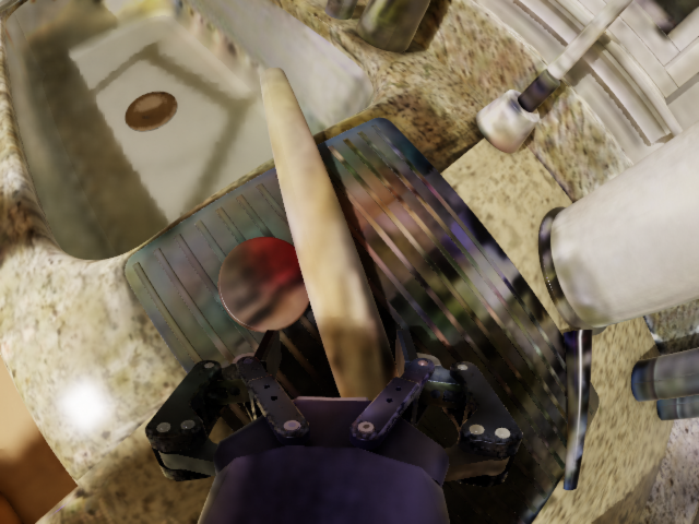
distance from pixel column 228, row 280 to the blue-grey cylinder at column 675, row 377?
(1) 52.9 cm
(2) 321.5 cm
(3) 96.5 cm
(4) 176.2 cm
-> 1
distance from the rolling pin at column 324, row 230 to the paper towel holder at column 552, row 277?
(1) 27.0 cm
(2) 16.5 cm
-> 1
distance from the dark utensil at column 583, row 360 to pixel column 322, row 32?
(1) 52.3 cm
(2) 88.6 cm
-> 1
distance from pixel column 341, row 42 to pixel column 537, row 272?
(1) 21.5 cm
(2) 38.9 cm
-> 2
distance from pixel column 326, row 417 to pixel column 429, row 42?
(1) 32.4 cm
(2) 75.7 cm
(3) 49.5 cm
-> 3
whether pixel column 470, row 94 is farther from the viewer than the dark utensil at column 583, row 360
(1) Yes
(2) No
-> 1
